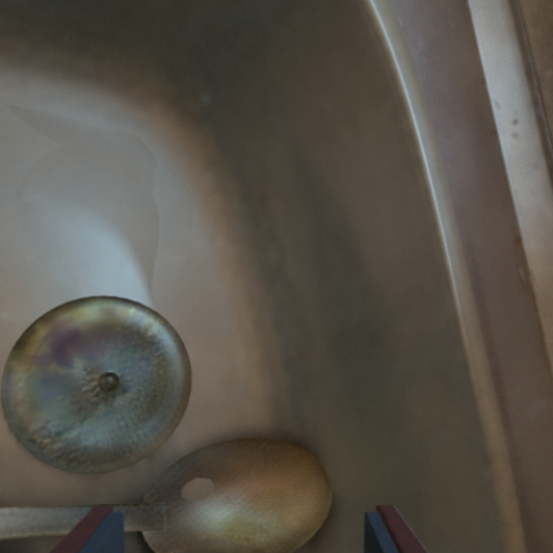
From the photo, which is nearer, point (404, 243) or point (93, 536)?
point (93, 536)

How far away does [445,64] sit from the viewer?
18.2 centimetres

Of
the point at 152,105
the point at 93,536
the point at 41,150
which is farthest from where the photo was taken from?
the point at 152,105

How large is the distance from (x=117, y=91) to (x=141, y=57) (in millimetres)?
21

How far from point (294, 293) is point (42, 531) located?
163 mm

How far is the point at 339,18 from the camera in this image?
17.2 cm

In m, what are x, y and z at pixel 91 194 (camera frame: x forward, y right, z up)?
(0.200, -0.095, 0.041)

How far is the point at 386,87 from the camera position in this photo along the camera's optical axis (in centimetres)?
16.9

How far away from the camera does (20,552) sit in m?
0.146

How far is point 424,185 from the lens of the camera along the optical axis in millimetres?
162

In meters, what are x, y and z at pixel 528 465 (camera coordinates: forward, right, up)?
(0.153, 0.106, -0.080)

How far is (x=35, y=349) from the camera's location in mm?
165

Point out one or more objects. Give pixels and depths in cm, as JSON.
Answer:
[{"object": "sink drain strainer", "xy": [108, 358], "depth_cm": 18.2}]

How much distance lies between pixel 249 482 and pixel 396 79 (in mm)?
209

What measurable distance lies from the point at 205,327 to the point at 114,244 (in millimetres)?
65

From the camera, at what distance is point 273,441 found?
203 millimetres

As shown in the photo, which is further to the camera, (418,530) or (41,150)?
(41,150)

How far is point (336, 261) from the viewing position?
0.195 metres
